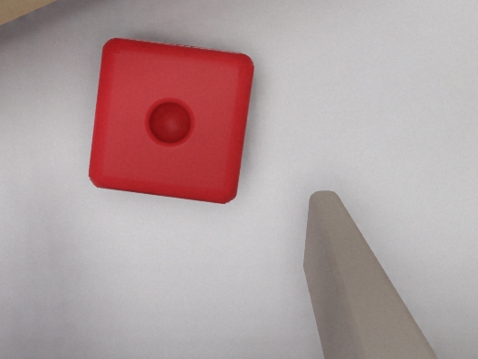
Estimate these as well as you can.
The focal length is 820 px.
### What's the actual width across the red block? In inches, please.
Roughly 1.3 in.

